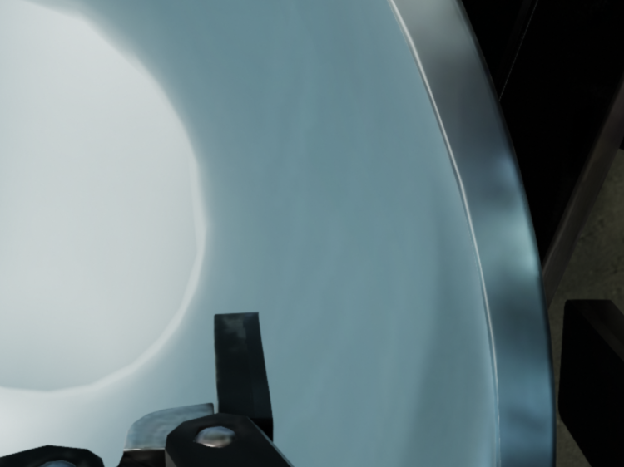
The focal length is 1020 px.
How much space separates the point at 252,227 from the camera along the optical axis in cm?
25.7

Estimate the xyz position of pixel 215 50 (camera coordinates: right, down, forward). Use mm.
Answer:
(-23, -43, 242)

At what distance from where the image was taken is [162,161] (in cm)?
26.4

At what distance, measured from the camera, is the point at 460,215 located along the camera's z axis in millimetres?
157

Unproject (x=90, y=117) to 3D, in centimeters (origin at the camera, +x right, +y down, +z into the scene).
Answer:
(-5.8, -3.0, 26.5)

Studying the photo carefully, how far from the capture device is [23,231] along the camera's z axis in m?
0.280

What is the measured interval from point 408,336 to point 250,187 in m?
0.068

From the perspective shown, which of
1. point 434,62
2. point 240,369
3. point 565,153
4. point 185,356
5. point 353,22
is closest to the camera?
point 434,62

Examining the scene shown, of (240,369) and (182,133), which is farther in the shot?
(182,133)

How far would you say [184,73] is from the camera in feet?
0.828

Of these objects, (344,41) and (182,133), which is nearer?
(344,41)

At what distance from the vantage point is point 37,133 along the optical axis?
0.887 feet

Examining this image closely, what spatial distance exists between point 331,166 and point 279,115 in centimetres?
2.0

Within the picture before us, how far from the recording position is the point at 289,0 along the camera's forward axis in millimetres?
208

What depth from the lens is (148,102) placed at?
10.25 inches

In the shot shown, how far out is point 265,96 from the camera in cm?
23.7

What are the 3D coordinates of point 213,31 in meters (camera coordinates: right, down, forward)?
(-0.023, -0.047, 0.238)

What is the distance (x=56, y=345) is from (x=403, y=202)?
0.440 ft

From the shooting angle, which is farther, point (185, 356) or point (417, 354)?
point (185, 356)

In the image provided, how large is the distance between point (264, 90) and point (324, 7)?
0.141 ft

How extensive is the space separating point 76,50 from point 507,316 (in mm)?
170

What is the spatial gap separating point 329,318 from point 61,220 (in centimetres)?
8.5

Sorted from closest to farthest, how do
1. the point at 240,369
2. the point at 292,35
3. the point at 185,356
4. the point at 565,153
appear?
the point at 240,369, the point at 292,35, the point at 565,153, the point at 185,356
